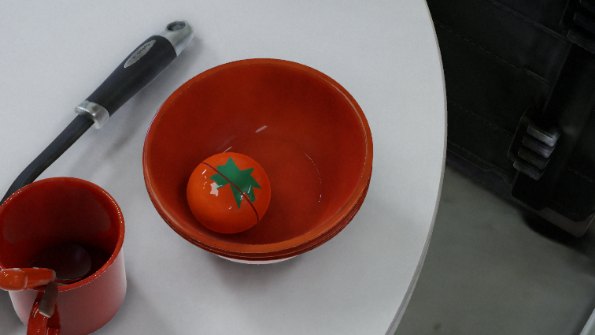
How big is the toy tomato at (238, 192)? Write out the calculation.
True size ≈ 5.9 cm
Opposite edges: (186, 192), (270, 192)
Apparent size = 270 − 186 = 84 px
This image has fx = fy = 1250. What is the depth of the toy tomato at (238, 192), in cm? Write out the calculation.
Distance = focal length × true size ÷ apparent size = 1250 × 5.9 ÷ 84 = 87.8 cm
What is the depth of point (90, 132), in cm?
96.1
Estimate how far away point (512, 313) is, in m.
1.727
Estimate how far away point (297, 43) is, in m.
1.024
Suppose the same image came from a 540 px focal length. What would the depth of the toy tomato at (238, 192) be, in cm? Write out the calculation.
Distance = focal length × true size ÷ apparent size = 540 × 5.9 ÷ 84 = 37.9 cm
